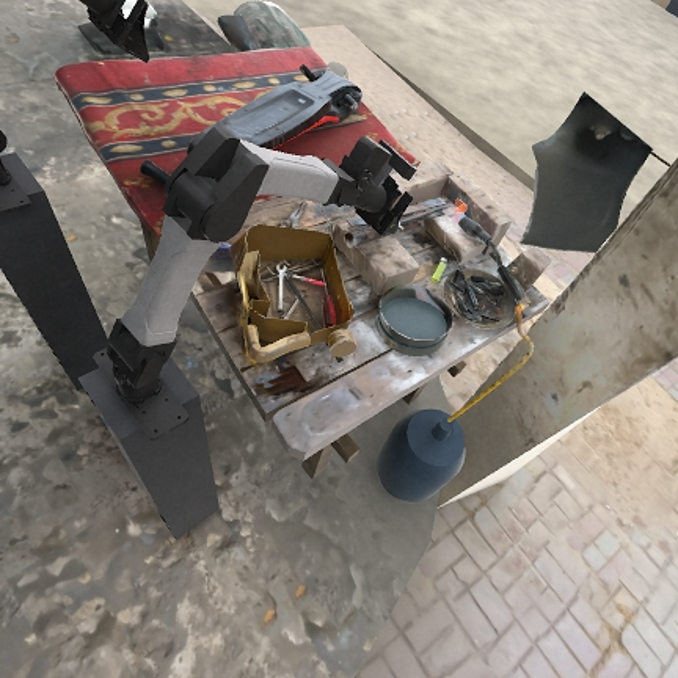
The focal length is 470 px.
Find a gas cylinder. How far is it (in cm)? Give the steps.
Position in the image: (422, 440)
Edges: (394, 428), (447, 481)
Size in pixels = sqrt((447 - 394)^2 + (481 - 428)^2) = 75 px
Real size ≈ 22.0 cm
Distance from the camera = focal length * real size / size in pixels = 470 * 22.0 / 75 = 137.9 cm
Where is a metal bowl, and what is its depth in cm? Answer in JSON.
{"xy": [507, 303], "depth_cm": 110.7}
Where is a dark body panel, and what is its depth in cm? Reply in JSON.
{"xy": [584, 200], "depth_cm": 118.2}
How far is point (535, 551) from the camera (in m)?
2.055
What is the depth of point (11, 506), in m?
1.313
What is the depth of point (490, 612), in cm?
186.8
